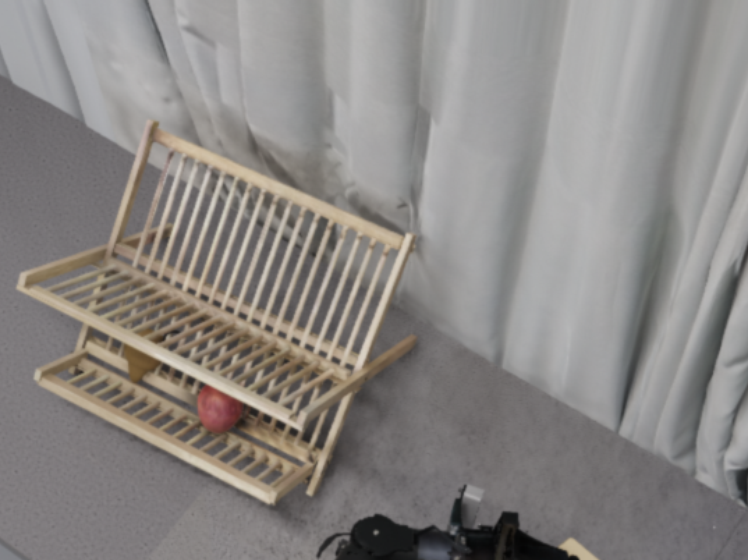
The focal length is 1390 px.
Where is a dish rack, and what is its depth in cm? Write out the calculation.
Pixel: (286, 442)
Opposite edges: (149, 441), (282, 183)
Apparent size = sqrt((282 - 149)^2 + (441 - 183)^2) = 290 px
Actual size: about 39.6 cm
Depth = focal length * actual size / apparent size = 1390 * 39.6 / 290 = 189.8 cm
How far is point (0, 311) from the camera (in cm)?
213.9
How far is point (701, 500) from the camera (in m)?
1.916
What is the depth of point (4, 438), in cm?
203.6
